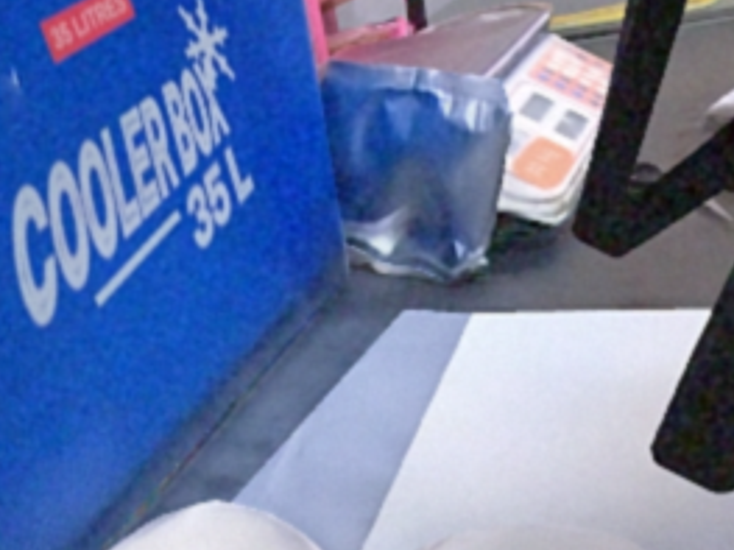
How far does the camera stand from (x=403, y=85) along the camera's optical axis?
59.5 cm

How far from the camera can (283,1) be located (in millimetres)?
538

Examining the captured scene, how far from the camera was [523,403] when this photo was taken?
44.1cm

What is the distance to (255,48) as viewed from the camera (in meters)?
0.508

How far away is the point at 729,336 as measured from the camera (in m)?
0.117

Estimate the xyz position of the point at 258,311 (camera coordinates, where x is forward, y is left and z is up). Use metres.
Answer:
(0.514, 0.076, -0.029)

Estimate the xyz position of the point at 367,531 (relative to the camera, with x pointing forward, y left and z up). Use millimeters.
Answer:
(373, 2, -132)

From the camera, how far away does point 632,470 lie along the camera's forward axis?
0.376m

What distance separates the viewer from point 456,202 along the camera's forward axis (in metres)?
0.592

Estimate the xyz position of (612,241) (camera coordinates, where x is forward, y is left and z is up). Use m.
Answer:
(0.215, -0.061, 0.005)

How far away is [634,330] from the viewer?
48.9cm

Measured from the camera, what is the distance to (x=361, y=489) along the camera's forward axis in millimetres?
403
